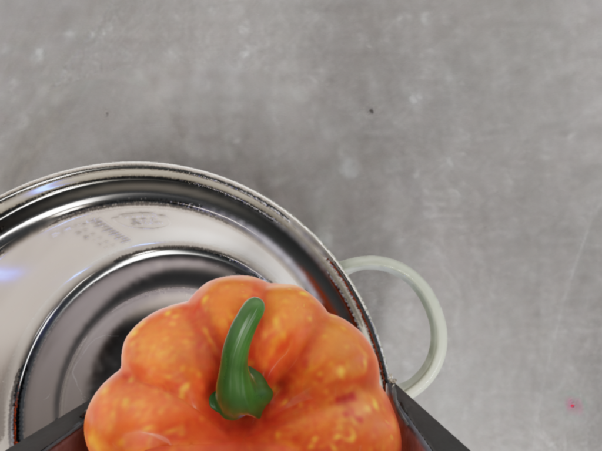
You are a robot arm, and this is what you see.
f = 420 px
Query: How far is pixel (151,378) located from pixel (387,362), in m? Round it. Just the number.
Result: 0.24
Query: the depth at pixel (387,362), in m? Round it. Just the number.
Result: 0.31
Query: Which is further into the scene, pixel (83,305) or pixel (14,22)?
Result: pixel (14,22)
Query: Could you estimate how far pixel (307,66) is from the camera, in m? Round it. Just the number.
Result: 0.37
